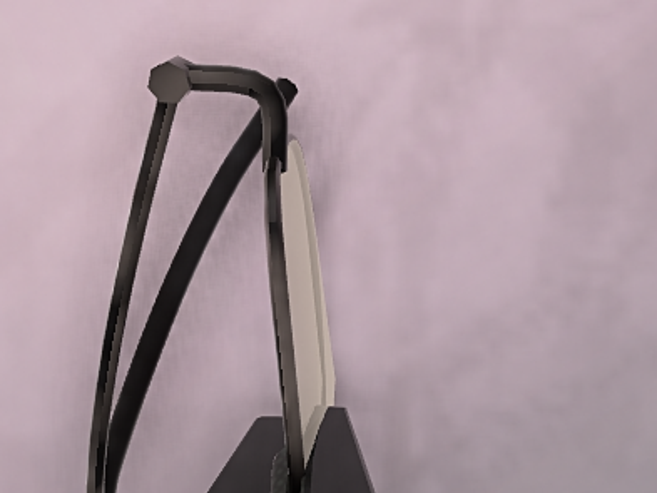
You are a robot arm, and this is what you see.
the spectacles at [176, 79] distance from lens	71 millimeters
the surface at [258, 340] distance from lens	111 millimeters
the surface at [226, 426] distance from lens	115 millimeters
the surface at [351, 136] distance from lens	102 millimeters
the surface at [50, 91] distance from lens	102 millimeters
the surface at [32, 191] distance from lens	106 millimeters
